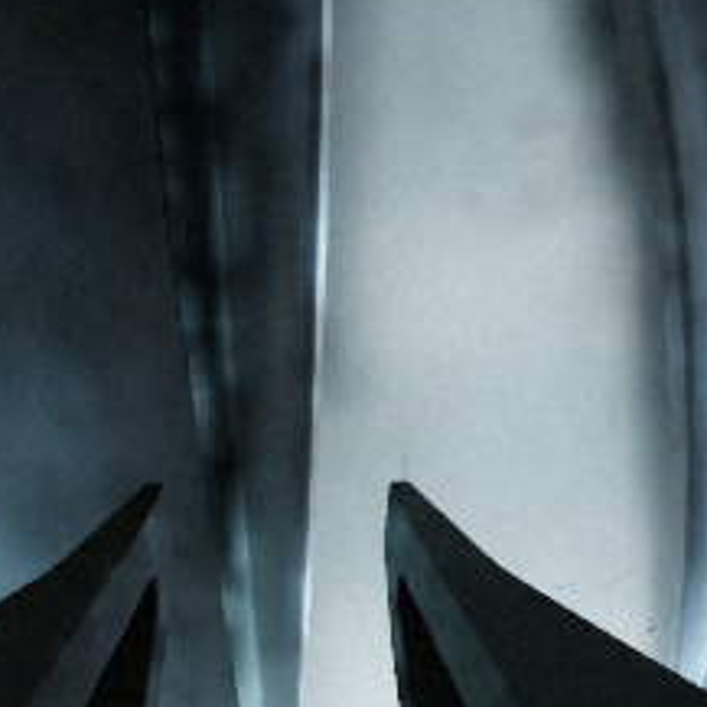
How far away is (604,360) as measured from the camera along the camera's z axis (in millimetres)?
125

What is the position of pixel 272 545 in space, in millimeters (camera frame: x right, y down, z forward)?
(-13, 31, 115)

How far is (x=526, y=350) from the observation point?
0.121 meters

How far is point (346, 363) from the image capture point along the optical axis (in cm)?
11.9

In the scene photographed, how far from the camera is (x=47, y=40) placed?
73 mm

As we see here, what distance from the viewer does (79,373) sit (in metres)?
0.110

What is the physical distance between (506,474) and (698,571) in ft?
0.158

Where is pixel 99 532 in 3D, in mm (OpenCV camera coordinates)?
(-31, 23, 88)

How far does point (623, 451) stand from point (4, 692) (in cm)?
12.5

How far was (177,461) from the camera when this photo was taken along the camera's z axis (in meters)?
0.127

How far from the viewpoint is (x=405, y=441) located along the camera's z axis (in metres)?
0.134

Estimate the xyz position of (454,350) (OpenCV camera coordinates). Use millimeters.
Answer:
(16, 0, 119)

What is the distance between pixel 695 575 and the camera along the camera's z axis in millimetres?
142

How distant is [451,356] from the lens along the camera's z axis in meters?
0.120
